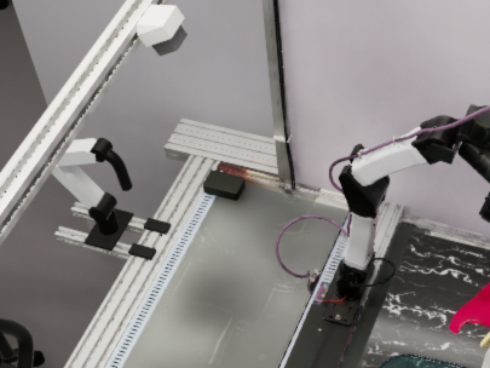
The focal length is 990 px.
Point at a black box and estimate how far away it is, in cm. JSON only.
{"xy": [228, 182], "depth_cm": 261.6}
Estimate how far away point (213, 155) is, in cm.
271.9
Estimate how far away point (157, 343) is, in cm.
236.9
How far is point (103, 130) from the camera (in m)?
2.981
